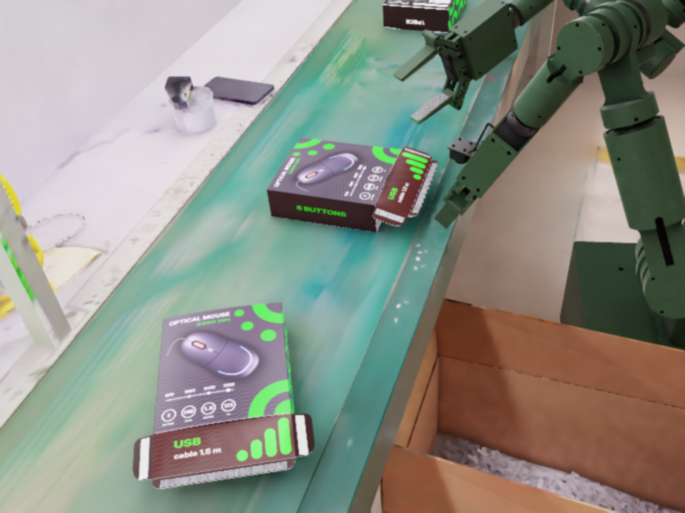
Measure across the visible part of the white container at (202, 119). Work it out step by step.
Physical span ≈ 7.9 cm
Opposite edges: (174, 116), (214, 104)
Span in the image = sqrt((214 - 174)^2 + (116 - 104)^2) = 42 px
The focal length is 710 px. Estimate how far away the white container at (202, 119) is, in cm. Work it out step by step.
Distance from the camera = focal length * physical span / span in the image = 710 * 7.9 / 42 = 133.5 cm
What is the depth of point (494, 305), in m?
2.04
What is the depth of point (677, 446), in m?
1.30
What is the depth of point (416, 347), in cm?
99.2
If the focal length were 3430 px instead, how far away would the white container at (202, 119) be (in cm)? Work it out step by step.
Distance from the camera = focal length * physical span / span in the image = 3430 * 7.9 / 42 = 645.2 cm
